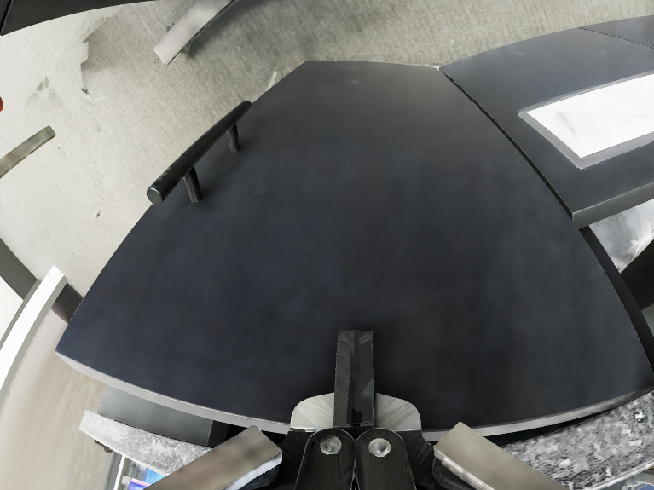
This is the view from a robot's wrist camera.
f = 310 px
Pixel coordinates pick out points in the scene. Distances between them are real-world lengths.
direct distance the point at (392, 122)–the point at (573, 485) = 327 millimetres
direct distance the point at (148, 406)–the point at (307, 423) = 327 millimetres
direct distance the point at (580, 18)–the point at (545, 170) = 793 millimetres
